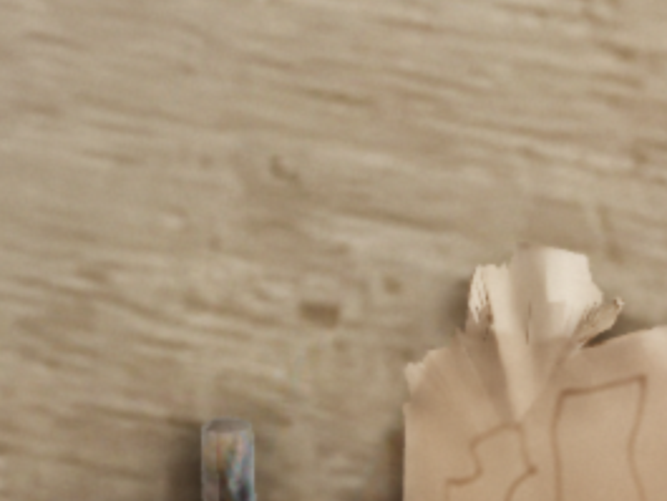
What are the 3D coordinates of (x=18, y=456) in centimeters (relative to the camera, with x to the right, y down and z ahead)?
(-5.8, 3.8, 14.9)

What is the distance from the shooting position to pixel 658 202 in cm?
16.3

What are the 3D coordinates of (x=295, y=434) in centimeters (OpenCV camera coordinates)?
(-0.8, 3.3, 15.5)

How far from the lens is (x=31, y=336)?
148 millimetres

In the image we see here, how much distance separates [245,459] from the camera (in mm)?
146

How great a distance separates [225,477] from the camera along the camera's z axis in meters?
0.144

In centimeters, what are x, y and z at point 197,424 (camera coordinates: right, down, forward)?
(-2.6, 3.2, 15.3)

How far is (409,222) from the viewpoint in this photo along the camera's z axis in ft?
0.514

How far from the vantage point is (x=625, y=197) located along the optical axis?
162 mm

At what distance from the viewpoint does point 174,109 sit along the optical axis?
150 millimetres

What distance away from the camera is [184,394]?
0.499 feet

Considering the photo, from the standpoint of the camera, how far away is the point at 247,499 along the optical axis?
0.146 metres
